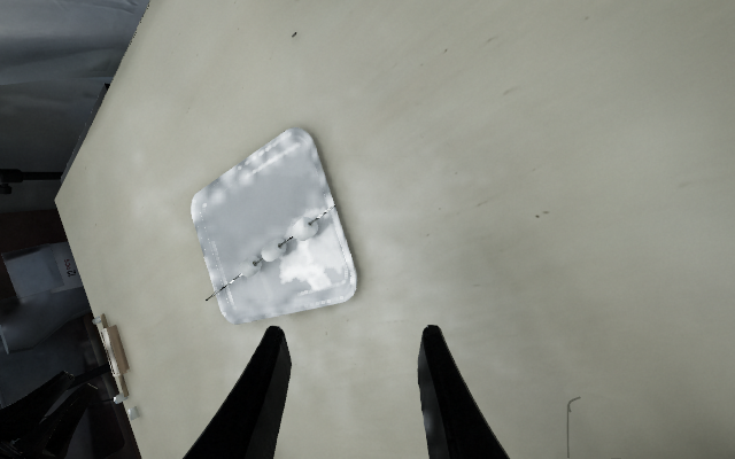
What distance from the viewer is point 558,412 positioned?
0.265 meters

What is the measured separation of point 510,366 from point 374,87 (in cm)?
27.1

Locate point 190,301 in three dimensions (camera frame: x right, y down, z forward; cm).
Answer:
(-29.4, 11.9, 56.0)

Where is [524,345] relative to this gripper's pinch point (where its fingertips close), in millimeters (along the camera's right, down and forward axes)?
(131, 53, 152)

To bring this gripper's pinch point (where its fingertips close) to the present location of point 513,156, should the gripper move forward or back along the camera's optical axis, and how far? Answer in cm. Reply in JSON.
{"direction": "forward", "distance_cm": 13.6}

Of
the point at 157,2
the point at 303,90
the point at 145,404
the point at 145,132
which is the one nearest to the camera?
the point at 303,90

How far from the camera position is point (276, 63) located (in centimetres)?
37.5

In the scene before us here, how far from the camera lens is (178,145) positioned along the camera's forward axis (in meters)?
0.509

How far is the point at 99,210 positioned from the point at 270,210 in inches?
21.50

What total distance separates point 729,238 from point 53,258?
1859mm

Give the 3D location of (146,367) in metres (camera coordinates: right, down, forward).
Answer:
(-0.459, 0.288, 0.702)

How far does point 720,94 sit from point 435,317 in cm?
24.1

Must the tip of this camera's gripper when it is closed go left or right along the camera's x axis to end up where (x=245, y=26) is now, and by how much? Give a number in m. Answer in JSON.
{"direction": "left", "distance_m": 0.137}

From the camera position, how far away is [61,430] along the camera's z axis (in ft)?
1.208

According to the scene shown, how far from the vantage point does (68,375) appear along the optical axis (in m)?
0.393

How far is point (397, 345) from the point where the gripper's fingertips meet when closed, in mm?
237

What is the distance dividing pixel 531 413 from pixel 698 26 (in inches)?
11.22

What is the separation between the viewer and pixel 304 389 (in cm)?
43.1

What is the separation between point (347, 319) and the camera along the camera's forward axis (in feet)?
1.225

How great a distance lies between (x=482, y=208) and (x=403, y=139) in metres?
0.093

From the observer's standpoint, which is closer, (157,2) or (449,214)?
(449,214)

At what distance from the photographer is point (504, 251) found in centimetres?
27.0

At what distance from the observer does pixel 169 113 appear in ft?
1.673

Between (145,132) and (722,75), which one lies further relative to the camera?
(145,132)

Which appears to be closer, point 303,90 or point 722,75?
point 722,75

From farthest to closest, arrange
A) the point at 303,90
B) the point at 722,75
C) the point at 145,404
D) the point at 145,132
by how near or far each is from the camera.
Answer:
1. the point at 145,404
2. the point at 145,132
3. the point at 303,90
4. the point at 722,75

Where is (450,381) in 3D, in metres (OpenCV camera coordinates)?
(0.023, 0.043, 0.095)
